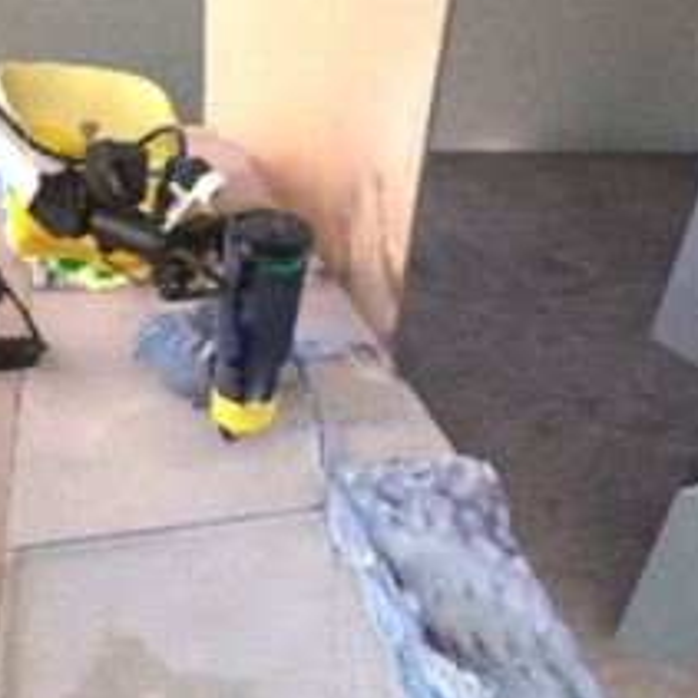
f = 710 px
**At what distance from the camera does the dark insulated tumbler at 249,372 appear in cm? Don't use digits.**
eighty-two centimetres

**Quick one: depth of the surface at 378,84 in cm? Don't use digits.**
one hundred twenty-one centimetres

**What's the range from the camera to the surface at 342,524 in cm? Don't use digits.**
eighty-seven centimetres

